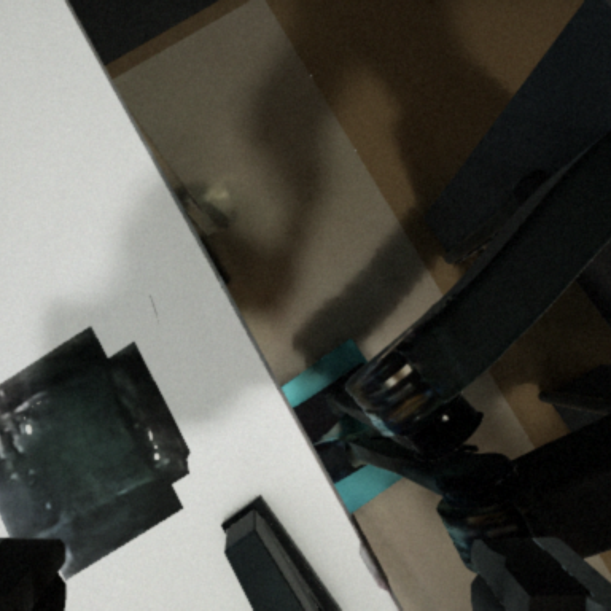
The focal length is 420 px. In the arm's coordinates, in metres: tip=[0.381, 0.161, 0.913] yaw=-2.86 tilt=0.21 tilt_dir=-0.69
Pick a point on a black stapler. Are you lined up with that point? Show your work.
Black stapler: at (247, 548)
Where the gripper would land: (314, 375)
Offset right in the picture ≈ -0.034 m
Offset up in the picture ≈ -0.071 m
Picture right, in the arm's axes = (cos(yaw), sin(yaw)) = (cos(-2.86), sin(-2.86)) = (-0.961, -0.278)
Picture up, in the arm's axes = (-sin(yaw), cos(yaw)) = (0.278, -0.961)
Move = offset right × picture right + offset up × picture up = -0.034 × (-0.961, -0.278) + (-0.071) × (0.278, -0.961) = (0.013, 0.078) m
Target = tip + move = (0.381, 0.161) + (0.013, 0.078) = (0.394, 0.239) m
Length of the move = √(0.013² + 0.078²) = 0.079 m
Lined up (within 0.02 m)? 0.079 ≥ 0.02, so no
